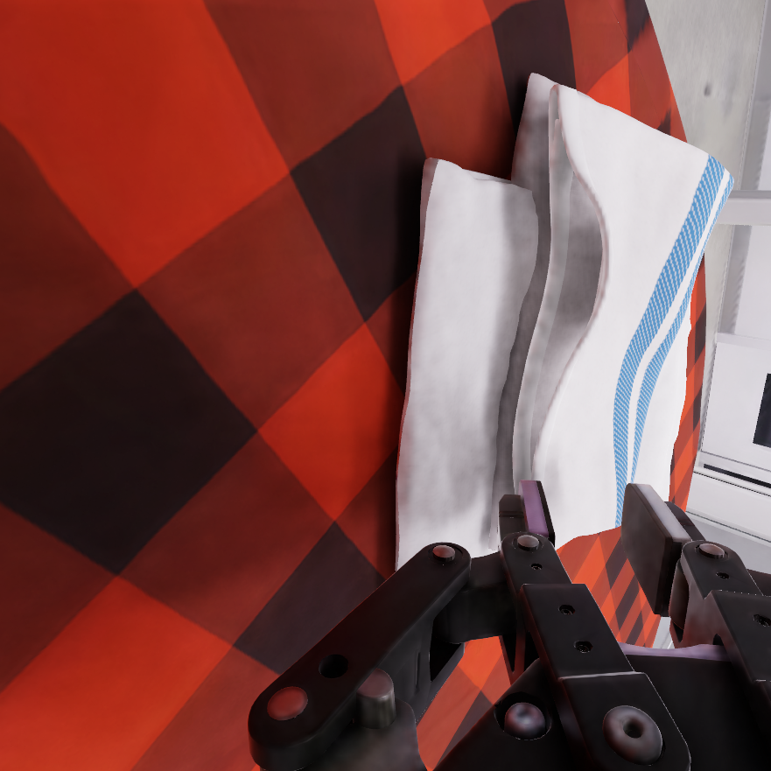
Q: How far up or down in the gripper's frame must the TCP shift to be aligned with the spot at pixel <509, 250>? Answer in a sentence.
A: For the arm to point straight at the spot at pixel <509, 250>, its up/down shift in gripper coordinates is 3.1 inches up.
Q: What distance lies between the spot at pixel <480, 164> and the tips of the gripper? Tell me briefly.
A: 4.4 inches from the fingertips.
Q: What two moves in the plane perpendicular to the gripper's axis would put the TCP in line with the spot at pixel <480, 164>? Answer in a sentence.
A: It's 1.3 inches to the left and 4.1 inches up in the gripper's frame.
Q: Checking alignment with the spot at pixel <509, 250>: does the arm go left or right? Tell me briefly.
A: Going by the photo, left.
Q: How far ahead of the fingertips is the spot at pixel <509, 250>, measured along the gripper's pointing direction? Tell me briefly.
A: Something like 0.4 inches.
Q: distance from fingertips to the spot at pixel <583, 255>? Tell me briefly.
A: Estimated at 3.1 inches.
